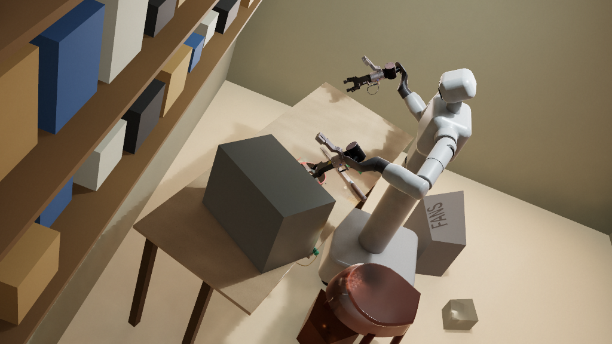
Operator: depth from camera for the reddish-brown stool at (396, 306)
Robot: ~2.78 meters
Operator: depth from camera for the large dark grey box at (277, 194)
Robot: ~2.12 meters
Operator: depth from camera for point (403, 247)
Robot: ~3.38 meters
Operator: depth from camera for point (142, 279)
Robot: ~2.51 meters
Operator: depth from camera for point (416, 236)
Robot: ~3.49 meters
Operator: depth from camera for point (288, 168)
Robot: ~2.24 meters
Operator: What depth would a depth sensor at the camera report for point (298, 209)?
Robot: ~2.10 meters
